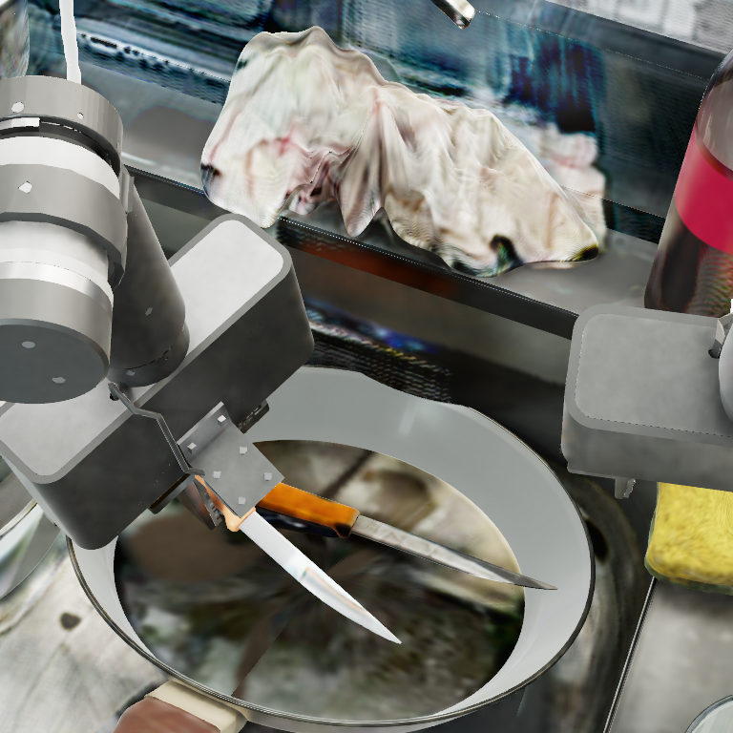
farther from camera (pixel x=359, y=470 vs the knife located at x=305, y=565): pixel x=359, y=470
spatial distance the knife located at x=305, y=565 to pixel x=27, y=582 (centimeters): 20.3
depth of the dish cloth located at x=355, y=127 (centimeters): 92.9
